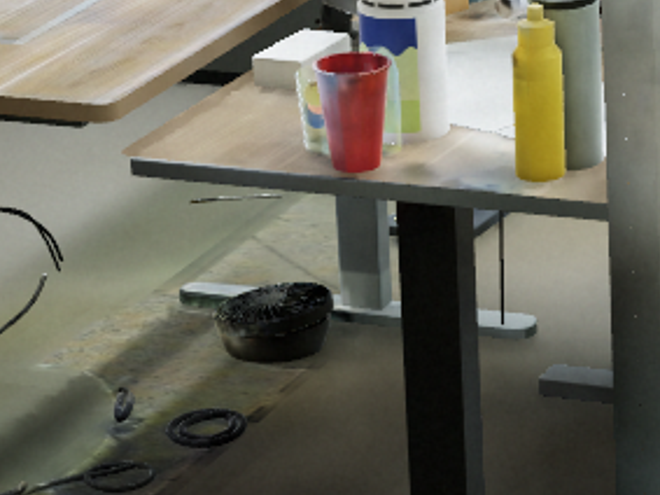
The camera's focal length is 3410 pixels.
Depth-wise, which is further back, the grey-green cylinder at (577,43) or the spot at (260,222)?
Farther: the spot at (260,222)

How far into the scene is the spot at (150,5), counting from the camera?
I'd estimate 4.72 m.

depth from camera for the red cup at (355,134)
Close to 4.16 m.

Could you figure out which of the spot at (551,279) and the white canister at (418,50) is farther away?
The farther one is the spot at (551,279).

Is the yellow bottle at (528,103) farther from the camera than the spot at (38,323)?
No

